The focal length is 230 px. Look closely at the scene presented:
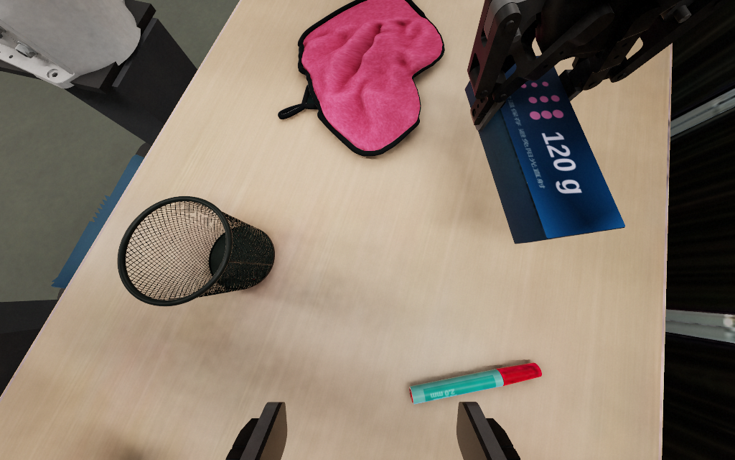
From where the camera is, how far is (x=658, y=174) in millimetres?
324

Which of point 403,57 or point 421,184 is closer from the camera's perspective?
point 421,184

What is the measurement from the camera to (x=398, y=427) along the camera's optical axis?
0.252 meters

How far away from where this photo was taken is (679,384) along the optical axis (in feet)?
1.633

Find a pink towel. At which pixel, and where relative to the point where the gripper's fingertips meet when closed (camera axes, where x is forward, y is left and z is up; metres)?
(376, 93), offset (0.215, -0.010, 0.270)

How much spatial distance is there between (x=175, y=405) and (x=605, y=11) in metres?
0.473

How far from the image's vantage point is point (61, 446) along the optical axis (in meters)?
0.246

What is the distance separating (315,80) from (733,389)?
905 millimetres

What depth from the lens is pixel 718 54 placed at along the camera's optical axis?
45.8 cm

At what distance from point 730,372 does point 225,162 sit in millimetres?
951

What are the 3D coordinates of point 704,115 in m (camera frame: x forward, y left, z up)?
(0.541, -0.782, 0.266)

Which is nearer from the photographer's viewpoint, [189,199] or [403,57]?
[189,199]

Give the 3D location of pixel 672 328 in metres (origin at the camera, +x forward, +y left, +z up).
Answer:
(0.522, -0.681, -0.221)

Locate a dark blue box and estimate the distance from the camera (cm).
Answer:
(529, 151), 18.4 cm

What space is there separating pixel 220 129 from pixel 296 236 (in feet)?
0.643

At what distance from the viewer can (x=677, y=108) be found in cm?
56.7

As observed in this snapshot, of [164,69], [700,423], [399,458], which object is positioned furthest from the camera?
[700,423]

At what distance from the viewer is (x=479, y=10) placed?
391 millimetres

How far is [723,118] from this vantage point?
51.8 cm

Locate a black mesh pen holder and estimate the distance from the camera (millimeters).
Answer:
(226, 253), 194 millimeters
